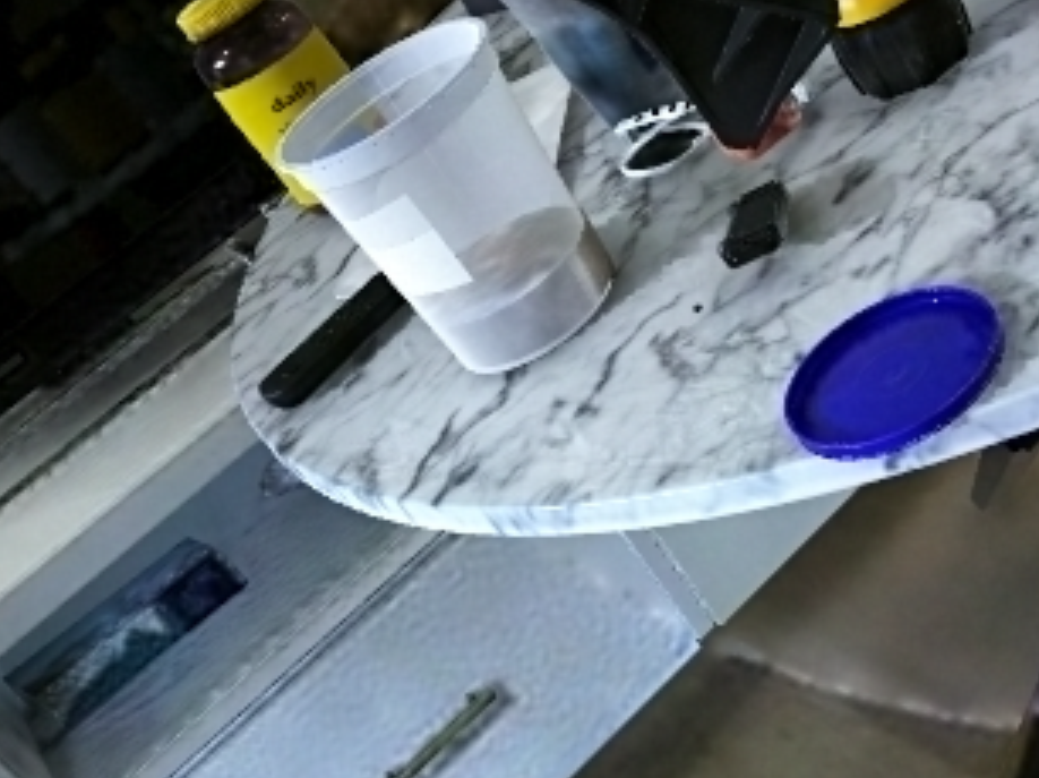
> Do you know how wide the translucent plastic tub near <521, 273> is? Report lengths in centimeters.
9.4
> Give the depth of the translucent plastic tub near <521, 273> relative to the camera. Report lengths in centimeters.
74.1
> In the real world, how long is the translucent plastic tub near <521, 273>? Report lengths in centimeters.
17.0
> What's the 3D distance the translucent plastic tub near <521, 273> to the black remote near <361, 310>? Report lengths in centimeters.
17.6
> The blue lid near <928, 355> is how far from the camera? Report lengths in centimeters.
59.5
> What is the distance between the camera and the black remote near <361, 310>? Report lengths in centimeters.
88.2
